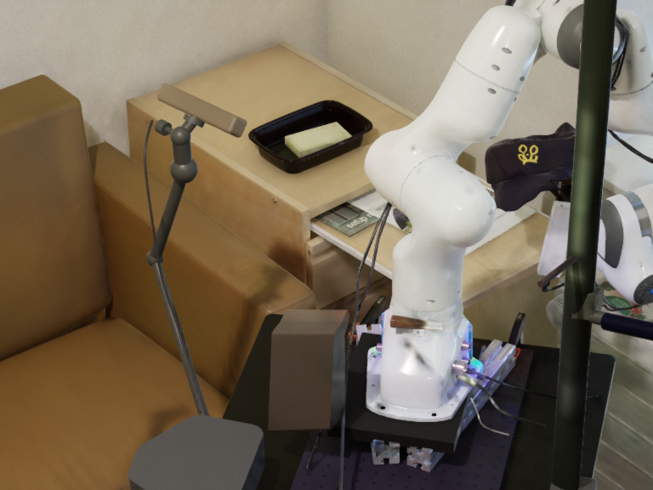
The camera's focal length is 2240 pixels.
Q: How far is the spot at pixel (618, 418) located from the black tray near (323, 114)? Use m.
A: Approximately 0.83 m.
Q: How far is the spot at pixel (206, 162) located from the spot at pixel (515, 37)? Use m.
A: Approximately 1.15 m.
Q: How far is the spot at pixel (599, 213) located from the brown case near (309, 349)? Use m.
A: Approximately 0.51 m.
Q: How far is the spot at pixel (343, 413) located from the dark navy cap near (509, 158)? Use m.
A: Approximately 0.70 m.
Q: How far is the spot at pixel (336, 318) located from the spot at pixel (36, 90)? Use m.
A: Approximately 1.14 m.
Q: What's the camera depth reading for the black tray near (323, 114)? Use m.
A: Approximately 4.39 m.
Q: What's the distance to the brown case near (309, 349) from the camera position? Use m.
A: Approximately 3.36 m.
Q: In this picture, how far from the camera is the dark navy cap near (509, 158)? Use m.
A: Approximately 3.93 m.
